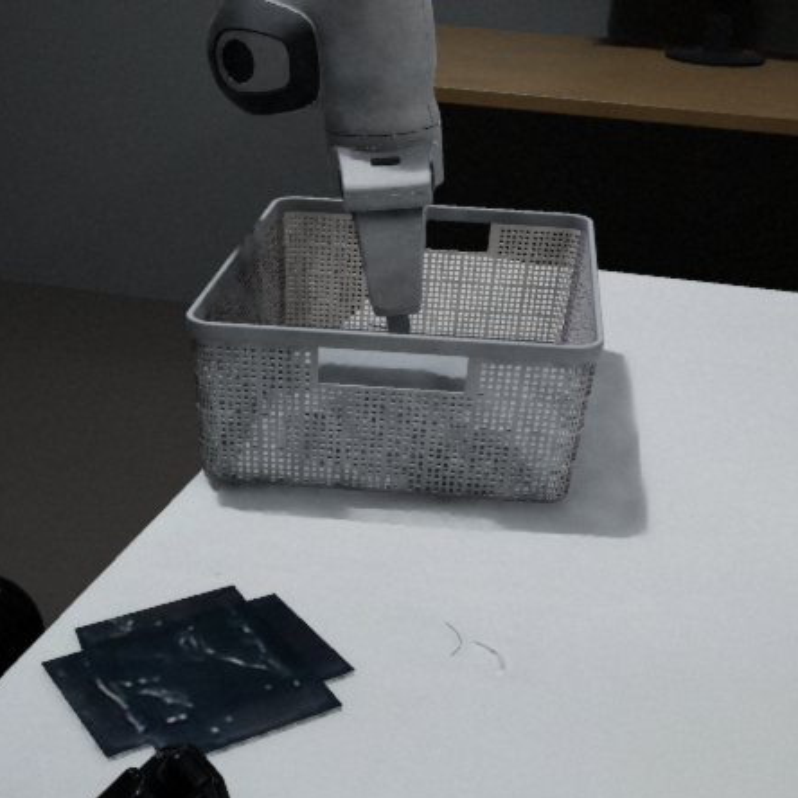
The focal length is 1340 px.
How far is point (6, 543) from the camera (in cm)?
224.0
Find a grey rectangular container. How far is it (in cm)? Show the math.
Location: (487, 396)
Edges: (192, 335), (596, 360)
Span in the image = √((596 − 192)² + (360 − 335)²) = 405 px
Actual span ≈ 28.8 cm
Depth = focal length × actual span / span in the image = 1340 × 28.8 / 405 = 95.3 cm
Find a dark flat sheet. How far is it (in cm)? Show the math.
Location: (198, 685)
Edges: (72, 709), (324, 639)
Span in the image = √((324 − 72)² + (709 − 639)²) = 262 px
Actual span ≈ 15.3 cm
Depth = focal length × actual span / span in the image = 1340 × 15.3 / 262 = 78.3 cm
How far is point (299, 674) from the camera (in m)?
0.788
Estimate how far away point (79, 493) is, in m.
2.417
